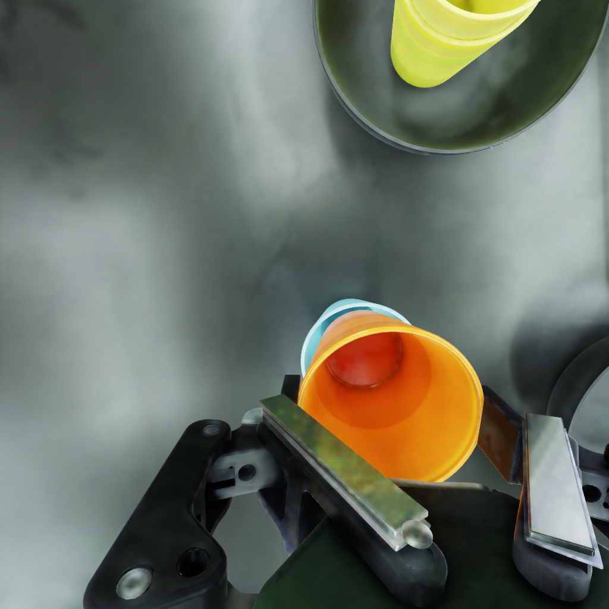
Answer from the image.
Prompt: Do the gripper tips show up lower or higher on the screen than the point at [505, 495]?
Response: higher

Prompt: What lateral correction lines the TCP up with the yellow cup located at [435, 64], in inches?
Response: right by 1.7 inches

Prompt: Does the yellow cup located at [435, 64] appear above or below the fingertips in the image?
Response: above

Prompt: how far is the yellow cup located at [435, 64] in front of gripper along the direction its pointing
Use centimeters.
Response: 8.8 centimeters

